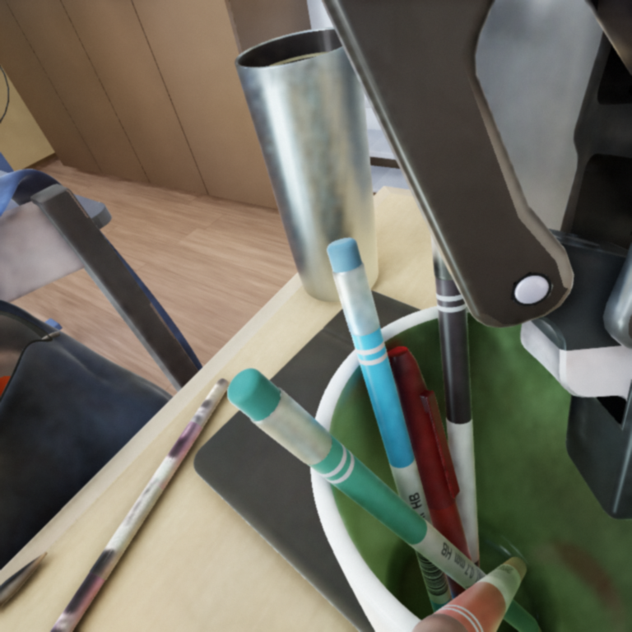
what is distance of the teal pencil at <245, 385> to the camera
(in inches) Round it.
Somewhere near 3 inches.
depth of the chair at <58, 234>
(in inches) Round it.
Maybe 18 inches.
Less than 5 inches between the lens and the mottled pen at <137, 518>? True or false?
False.
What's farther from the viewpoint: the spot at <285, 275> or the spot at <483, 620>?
That would be the spot at <285, 275>.
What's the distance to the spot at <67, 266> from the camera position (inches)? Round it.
The spot at <67, 266> sits about 18 inches away.
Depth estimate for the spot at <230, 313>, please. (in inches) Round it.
63 inches.
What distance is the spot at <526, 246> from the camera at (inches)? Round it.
The spot at <526, 246> sits about 2 inches away.
